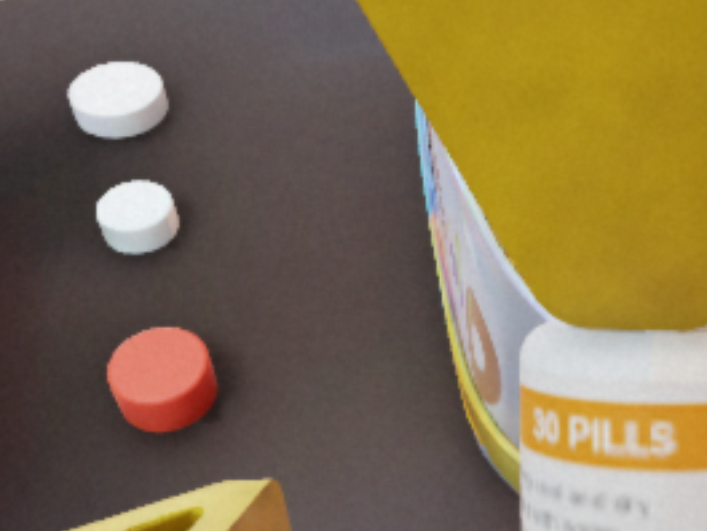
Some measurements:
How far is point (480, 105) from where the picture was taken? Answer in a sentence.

The depth is 6.3 cm.

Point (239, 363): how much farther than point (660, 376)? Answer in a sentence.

Point (239, 363) is farther by 21.9 cm.

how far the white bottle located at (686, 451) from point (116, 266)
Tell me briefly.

Roughly 27.2 cm.

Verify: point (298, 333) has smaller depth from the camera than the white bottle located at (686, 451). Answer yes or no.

no

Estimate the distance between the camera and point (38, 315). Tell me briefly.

Maybe 31.2 cm.

